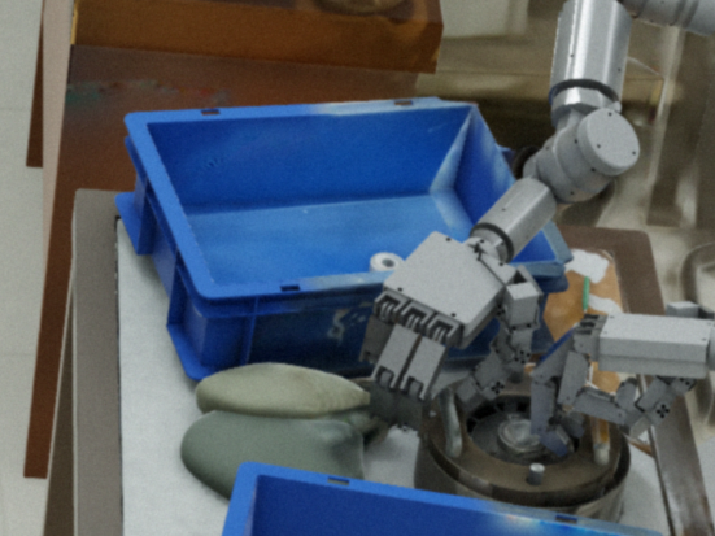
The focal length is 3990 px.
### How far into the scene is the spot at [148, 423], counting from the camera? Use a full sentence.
The spot at [148, 423] lies at roughly 3.92 m from the camera.

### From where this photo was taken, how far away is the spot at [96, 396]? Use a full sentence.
From the lens, the spot at [96, 396] is about 3.93 m away.

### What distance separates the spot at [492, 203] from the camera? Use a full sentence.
The camera is separated from the spot at [492, 203] by 4.18 m.

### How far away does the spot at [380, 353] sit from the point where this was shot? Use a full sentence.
In camera coordinates, the spot at [380, 353] has a depth of 3.80 m.

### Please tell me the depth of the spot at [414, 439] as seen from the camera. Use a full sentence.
Along the camera's viewing axis, the spot at [414, 439] is 3.95 m out.

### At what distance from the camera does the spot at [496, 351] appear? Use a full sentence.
From where the picture was taken, the spot at [496, 351] is about 3.86 m away.

